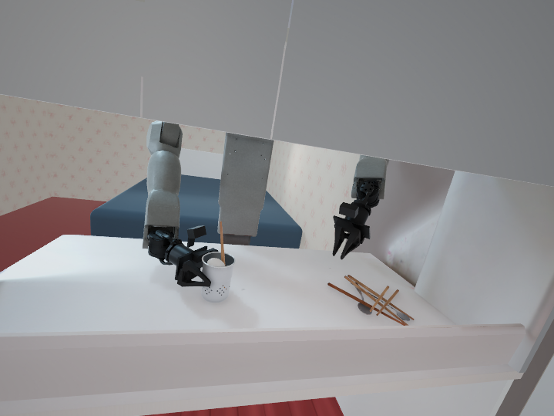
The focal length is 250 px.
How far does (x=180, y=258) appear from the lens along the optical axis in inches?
23.87

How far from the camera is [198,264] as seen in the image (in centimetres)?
68.2

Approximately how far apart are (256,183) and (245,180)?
45 millimetres

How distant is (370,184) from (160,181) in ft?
2.06

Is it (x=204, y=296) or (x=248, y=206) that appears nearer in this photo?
(x=204, y=296)

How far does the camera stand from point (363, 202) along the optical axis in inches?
27.58

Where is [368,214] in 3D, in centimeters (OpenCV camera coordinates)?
(26.0, 1.8, 71.2)

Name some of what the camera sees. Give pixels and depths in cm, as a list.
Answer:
- white utensil holder (223, 275): 59.1 cm

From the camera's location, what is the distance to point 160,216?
2.311 feet

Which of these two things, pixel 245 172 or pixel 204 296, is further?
pixel 245 172

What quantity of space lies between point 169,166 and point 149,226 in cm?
21.3

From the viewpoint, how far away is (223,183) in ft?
3.17

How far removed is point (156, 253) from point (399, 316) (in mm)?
690

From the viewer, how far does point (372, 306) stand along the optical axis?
2.182ft

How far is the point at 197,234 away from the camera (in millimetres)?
621

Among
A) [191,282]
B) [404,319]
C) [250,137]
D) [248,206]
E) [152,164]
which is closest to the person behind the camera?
[191,282]

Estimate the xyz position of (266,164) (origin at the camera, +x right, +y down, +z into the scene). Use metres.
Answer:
(-0.043, -0.173, 0.980)

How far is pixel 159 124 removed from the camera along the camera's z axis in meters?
0.86
